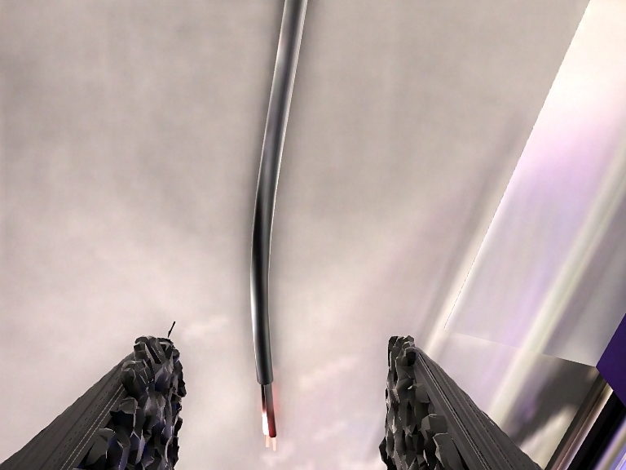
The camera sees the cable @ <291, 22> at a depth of 9.9 centimetres.
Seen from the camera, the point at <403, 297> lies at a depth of 12.4 centimetres.
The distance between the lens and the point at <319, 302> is 12.3 centimetres.
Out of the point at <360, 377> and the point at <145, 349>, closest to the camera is the point at <145, 349>.
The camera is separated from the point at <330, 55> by 10.5 centimetres.
